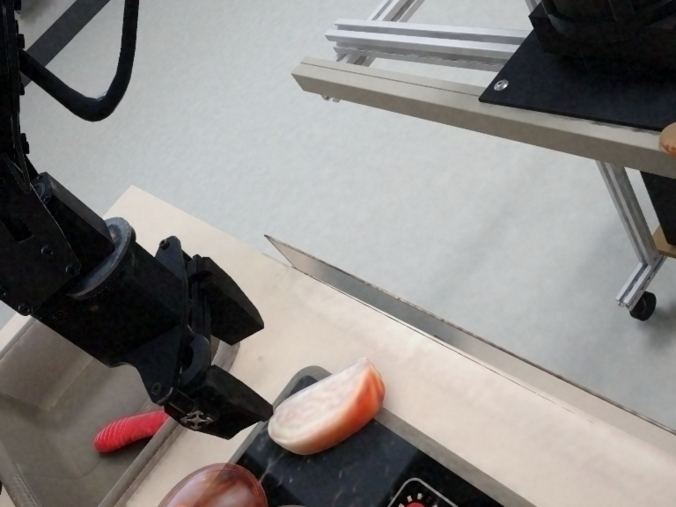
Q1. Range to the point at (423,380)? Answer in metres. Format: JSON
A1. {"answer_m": 0.377}

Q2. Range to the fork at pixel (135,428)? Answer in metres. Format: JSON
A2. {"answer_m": 0.546}

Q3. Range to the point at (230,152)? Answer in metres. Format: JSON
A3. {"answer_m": 1.961}

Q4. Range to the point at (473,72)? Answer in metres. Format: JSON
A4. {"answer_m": 1.610}

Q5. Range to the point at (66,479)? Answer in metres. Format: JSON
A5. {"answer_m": 0.543}

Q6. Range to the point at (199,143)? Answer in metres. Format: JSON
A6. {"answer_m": 2.087}

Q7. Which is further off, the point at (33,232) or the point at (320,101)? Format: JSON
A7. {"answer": "point at (320,101)"}

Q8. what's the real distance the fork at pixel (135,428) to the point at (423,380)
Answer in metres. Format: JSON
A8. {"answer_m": 0.265}

